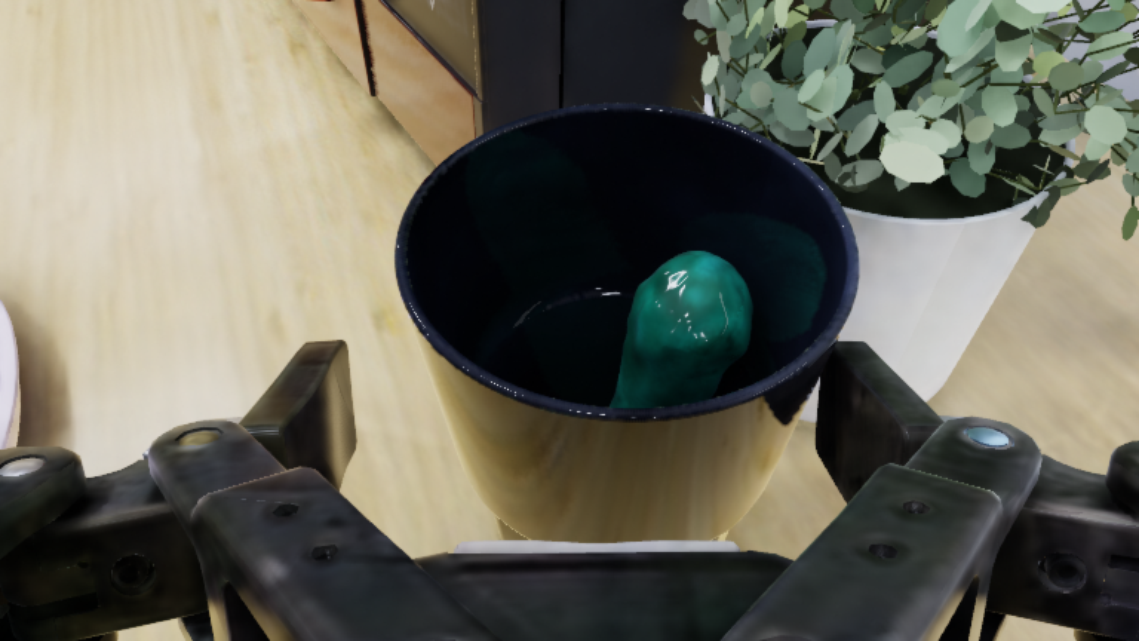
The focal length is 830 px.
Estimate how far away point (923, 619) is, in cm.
6.4
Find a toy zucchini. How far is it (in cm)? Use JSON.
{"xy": [671, 327], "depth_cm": 16.2}
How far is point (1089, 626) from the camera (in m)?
0.100
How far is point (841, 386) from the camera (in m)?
0.135
